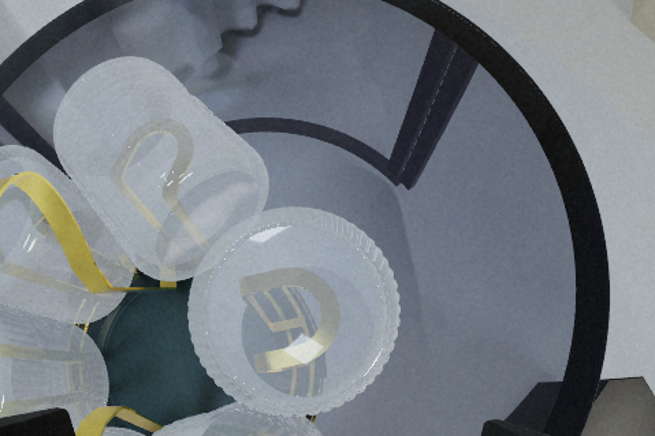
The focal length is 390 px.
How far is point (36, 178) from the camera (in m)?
0.114
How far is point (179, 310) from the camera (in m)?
0.281
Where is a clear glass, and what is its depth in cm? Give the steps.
Pixel: (275, 304)
Endpoints: (188, 311), (400, 311)
Apparent size = 400 − 188 = 212 px
Real size ≈ 6.8 cm
Depth = focal length × real size ÷ apparent size = 390 × 6.8 ÷ 212 = 12.5 cm
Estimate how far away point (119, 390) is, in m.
0.259
